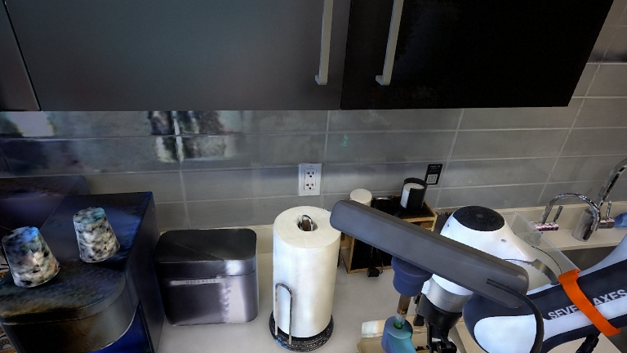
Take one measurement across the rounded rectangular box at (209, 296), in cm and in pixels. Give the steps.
True size ≈ 23.2 cm
Endpoints: (163, 305), (258, 288)
Size in the image = √((258 − 163)² + (305 − 288)²) = 97 px
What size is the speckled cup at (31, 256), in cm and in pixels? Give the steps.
True size ≈ 9.8 cm
Endpoints: (22, 227), (40, 284)
Size in the image = √((40 − 22)² + (284 − 227)²) = 60 px
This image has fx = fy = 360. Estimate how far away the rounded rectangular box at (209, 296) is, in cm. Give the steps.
Depth = focal length × true size / size in the image = 360 × 23.2 / 97 = 86.1 cm
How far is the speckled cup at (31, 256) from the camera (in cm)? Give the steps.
Depth = focal length × true size / size in the image = 360 × 9.8 / 60 = 58.8 cm
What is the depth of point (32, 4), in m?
0.454
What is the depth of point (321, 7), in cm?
51.7
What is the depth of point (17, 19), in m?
0.459
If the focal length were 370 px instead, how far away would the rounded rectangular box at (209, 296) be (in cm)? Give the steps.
Depth = focal length × true size / size in the image = 370 × 23.2 / 97 = 88.5 cm
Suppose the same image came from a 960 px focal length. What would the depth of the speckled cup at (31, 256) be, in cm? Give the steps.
Depth = focal length × true size / size in the image = 960 × 9.8 / 60 = 156.8 cm
